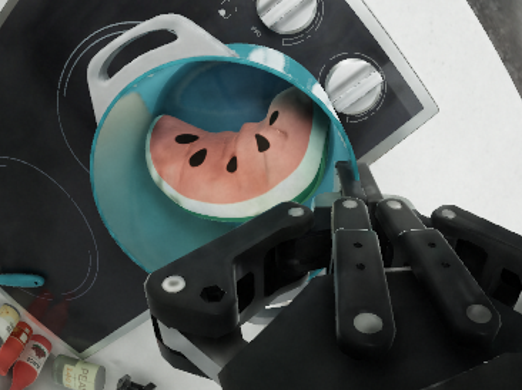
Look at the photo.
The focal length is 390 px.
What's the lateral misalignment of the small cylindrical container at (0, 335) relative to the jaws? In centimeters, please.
35.8 centimeters to the left
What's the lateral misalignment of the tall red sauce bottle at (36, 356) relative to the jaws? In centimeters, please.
33.0 centimeters to the left
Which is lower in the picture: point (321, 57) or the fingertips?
the fingertips
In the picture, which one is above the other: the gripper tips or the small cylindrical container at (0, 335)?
the gripper tips
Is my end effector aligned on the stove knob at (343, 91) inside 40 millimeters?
yes
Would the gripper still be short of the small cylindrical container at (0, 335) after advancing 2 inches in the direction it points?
yes
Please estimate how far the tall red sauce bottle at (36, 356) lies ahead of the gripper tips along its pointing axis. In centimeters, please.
8.3 centimeters
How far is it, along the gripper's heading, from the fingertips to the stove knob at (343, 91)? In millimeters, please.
104 millimeters
